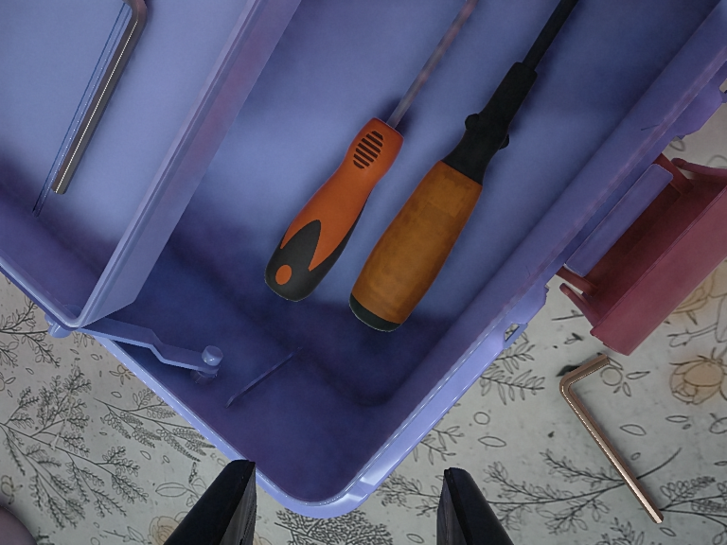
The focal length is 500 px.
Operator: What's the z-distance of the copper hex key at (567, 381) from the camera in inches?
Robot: 7.9 inches
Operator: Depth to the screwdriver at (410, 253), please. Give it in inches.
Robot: 7.3 inches
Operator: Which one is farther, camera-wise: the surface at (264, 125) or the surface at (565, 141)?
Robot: The surface at (264, 125)
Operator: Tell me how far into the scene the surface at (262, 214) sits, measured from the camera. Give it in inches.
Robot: 9.0 inches
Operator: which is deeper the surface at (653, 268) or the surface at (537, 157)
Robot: The surface at (537, 157)
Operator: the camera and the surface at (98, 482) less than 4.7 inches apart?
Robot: No
